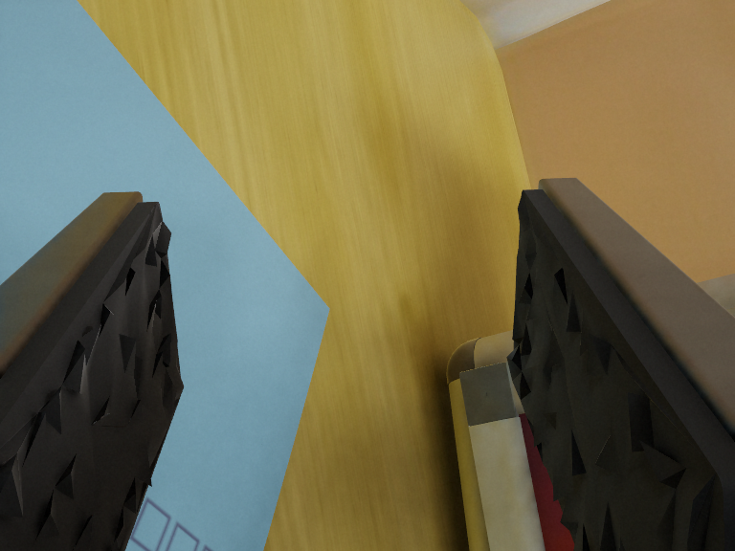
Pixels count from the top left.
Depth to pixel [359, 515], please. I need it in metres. about 0.248m
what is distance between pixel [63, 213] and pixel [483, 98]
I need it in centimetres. about 31.2cm
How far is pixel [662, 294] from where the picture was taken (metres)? about 0.060m
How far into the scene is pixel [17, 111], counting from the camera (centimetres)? about 17.6cm
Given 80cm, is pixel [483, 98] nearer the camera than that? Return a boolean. true
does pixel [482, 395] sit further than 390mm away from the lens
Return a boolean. false
